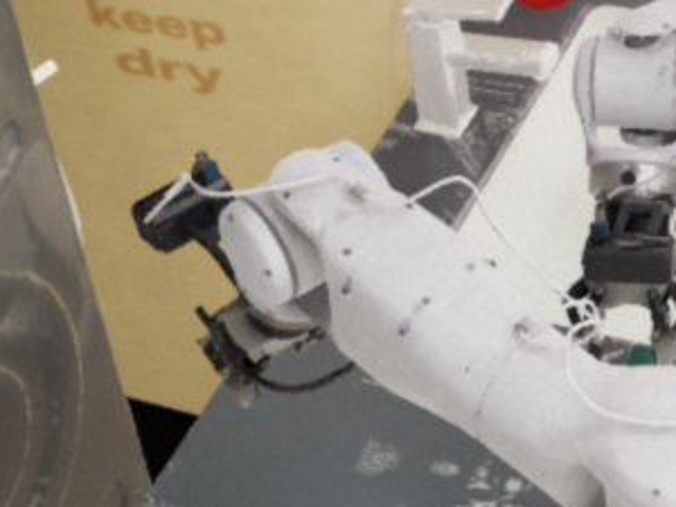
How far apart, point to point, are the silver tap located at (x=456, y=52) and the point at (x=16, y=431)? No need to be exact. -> 54 cm
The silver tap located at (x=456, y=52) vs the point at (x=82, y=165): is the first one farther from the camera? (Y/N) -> N
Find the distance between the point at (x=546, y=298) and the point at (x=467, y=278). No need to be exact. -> 85 cm
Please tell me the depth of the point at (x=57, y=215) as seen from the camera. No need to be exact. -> 230 cm
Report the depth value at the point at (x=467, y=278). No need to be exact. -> 149 cm
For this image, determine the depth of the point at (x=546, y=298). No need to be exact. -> 234 cm
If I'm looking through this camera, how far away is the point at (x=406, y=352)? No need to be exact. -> 149 cm
